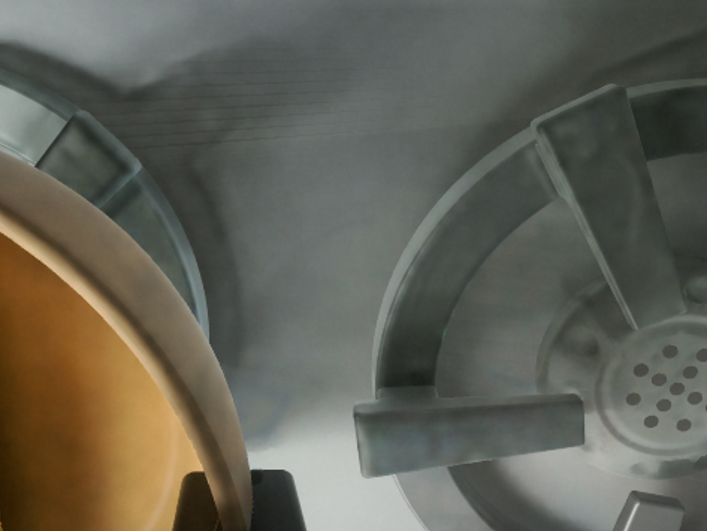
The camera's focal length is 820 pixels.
what in-plane offset gets the end effector aligned with the stove located at (604, 364) in the wrist cam view
Answer in mm. Tell me briefly.
=> Just 81mm right and 12mm up.
How far away along the pointing direction is the stove located at (604, 364) from the gripper fingertips (mm)? Tell me briefly.
=> About 60mm along the axis.
